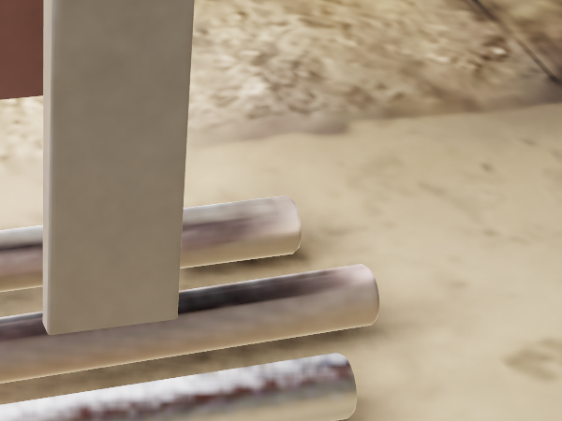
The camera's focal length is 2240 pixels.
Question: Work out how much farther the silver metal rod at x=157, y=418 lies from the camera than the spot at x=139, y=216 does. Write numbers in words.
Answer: seven centimetres

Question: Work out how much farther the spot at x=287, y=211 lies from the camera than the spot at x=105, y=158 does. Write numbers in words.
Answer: fourteen centimetres

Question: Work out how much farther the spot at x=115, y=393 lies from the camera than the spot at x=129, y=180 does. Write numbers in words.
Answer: seven centimetres

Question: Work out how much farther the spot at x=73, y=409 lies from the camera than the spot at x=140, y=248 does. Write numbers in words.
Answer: six centimetres

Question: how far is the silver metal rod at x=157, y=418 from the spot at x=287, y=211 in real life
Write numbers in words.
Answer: eight centimetres

